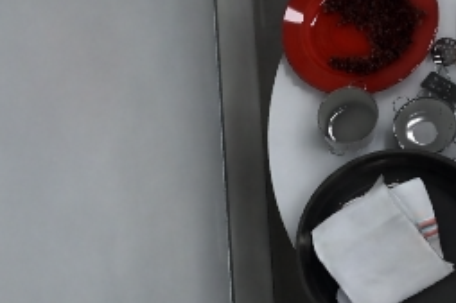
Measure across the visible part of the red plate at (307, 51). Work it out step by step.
True span: about 25.8 cm
Opposite edges: (281, 23), (438, 23)
Apparent span = 438 - 281 = 157 px
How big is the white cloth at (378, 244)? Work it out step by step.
True span: about 17.4 cm
Opposite edges: (327, 270), (434, 217)
Apparent span = sqrt((434 - 327)^2 + (270 - 217)^2) = 119 px
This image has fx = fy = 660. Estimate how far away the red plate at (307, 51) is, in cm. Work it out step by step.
Depth = focal length * true span / apparent span = 660 * 25.8 / 157 = 108.5 cm
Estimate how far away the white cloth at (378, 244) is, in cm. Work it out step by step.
Depth = focal length * true span / apparent span = 660 * 17.4 / 119 = 96.5 cm
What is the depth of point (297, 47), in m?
1.14
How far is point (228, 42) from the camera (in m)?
1.54
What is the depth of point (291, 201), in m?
1.12
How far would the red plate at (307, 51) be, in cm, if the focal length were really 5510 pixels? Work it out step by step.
Depth = focal length * true span / apparent span = 5510 * 25.8 / 157 = 905.5 cm
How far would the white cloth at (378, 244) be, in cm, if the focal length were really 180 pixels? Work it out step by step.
Depth = focal length * true span / apparent span = 180 * 17.4 / 119 = 26.3 cm
